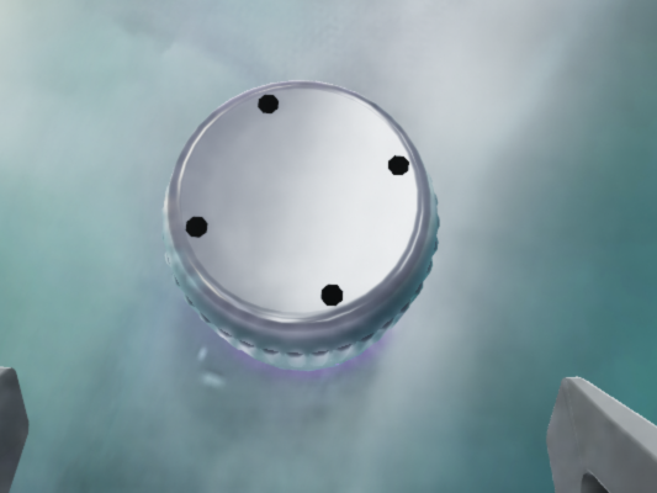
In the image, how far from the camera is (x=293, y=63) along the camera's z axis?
0.679ft

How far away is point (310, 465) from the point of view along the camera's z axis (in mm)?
176

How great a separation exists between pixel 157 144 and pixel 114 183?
0.056 feet

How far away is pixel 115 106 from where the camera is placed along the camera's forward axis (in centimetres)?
20.2

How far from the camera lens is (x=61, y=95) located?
7.98 inches

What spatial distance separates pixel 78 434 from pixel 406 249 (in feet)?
0.359

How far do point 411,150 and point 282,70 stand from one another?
8.9 centimetres

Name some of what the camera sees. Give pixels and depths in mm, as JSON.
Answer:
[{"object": "round loudspeaker", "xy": [301, 187], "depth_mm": 128}]

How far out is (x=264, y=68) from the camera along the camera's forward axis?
206mm

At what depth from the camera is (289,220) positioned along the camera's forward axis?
126mm

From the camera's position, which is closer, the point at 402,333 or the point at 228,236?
the point at 228,236

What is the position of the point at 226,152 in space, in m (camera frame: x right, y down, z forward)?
(-0.020, -0.019, 0.130)

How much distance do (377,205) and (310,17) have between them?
0.107 meters

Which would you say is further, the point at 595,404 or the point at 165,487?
the point at 165,487

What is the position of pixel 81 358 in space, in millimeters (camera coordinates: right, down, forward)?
(-68, 31, 182)

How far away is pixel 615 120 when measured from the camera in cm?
20.4

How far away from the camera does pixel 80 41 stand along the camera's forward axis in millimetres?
208

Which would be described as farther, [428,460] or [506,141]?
[506,141]
